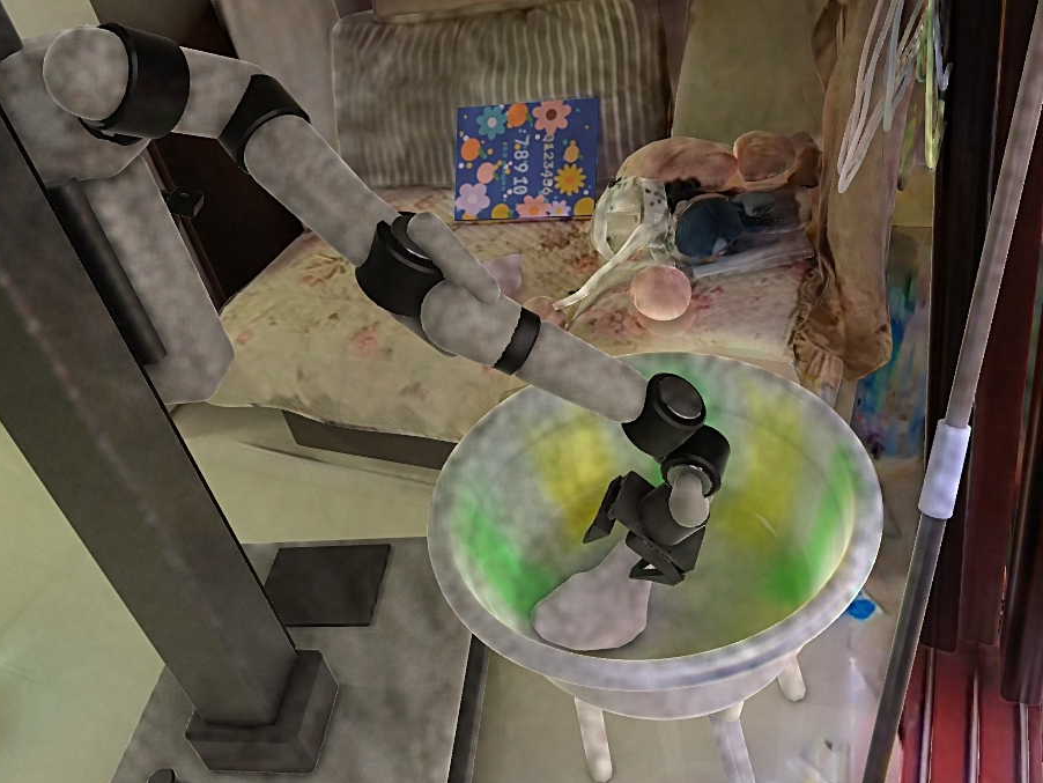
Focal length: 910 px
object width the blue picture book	29.3 centimeters
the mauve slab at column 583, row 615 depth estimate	106.1 centimeters
